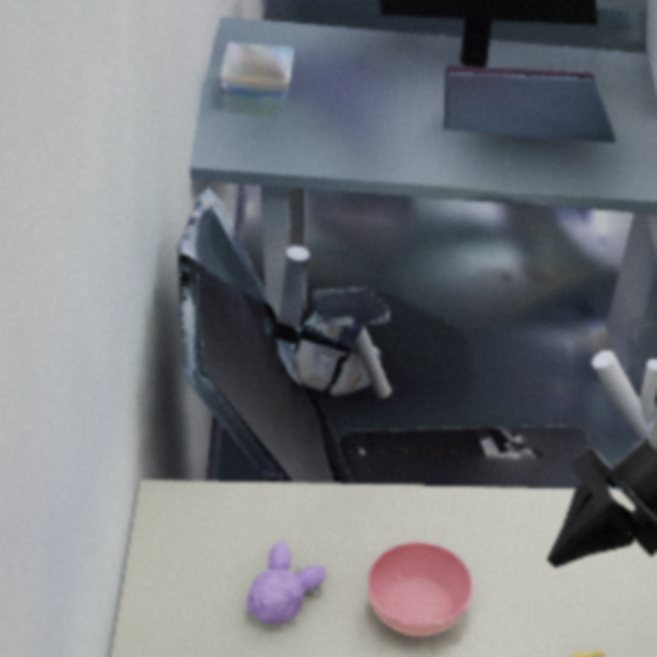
Does a 0.054 m opening suffice to grasp the pink bowl across its width?

Nope

Please determine how far apart the purple plush toy near x=283, y=598 and the pink bowl near x=410, y=605 are. Answer in m. Digits only.

0.17

